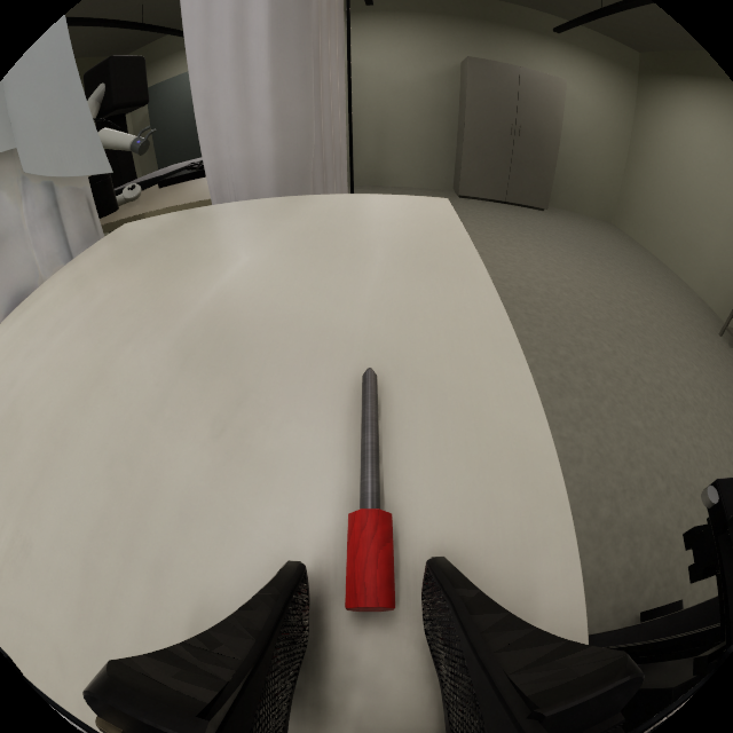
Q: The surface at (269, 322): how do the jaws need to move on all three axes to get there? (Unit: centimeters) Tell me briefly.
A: 6.7 cm left, 9.9 cm up and 13.3 cm forward, gripper frame.
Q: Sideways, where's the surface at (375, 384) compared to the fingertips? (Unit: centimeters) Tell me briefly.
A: Close to 0.4 cm right.
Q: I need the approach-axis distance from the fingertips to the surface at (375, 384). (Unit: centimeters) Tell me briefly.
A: About 7.7 cm, forward only.
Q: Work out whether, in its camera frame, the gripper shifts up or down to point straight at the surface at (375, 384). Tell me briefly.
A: Shift up.
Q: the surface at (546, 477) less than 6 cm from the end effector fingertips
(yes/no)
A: No.
